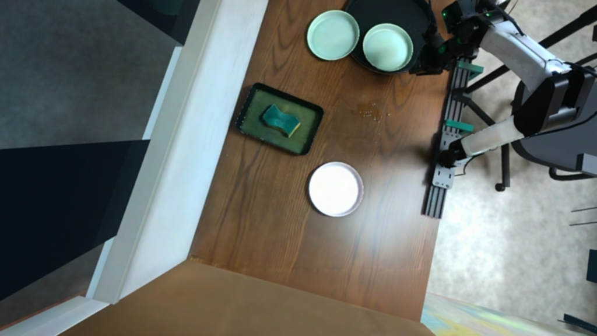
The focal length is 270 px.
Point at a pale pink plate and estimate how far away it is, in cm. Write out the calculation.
Location: (346, 191)
Endpoints: (309, 189), (363, 189)
Span in pixels = 363 − 309 = 54 px
Real span ≈ 18.4 cm
Distance = focal length × real span / span in pixels = 270 × 18.4 / 54 = 92.0 cm
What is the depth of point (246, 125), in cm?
93.4
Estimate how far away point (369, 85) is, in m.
0.982
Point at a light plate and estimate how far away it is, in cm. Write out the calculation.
Location: (393, 50)
Endpoints: (363, 47), (412, 47)
Span in pixels = 412 − 363 = 49 px
Real span ≈ 18.1 cm
Distance = focal length × real span / span in pixels = 270 × 18.1 / 49 = 99.7 cm
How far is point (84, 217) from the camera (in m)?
0.421
